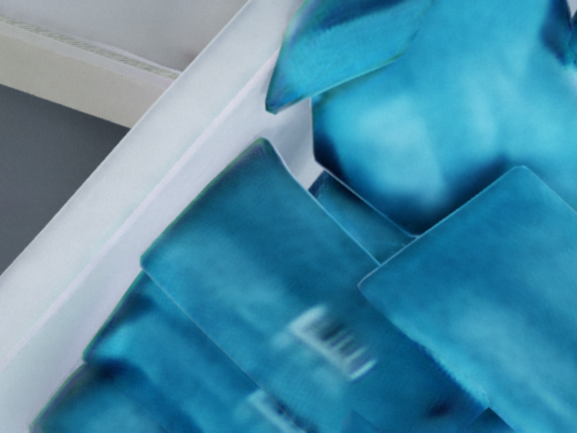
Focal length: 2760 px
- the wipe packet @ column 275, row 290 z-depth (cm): 82.0
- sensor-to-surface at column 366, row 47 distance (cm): 83.5
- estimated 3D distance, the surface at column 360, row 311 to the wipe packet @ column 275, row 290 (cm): 2.7
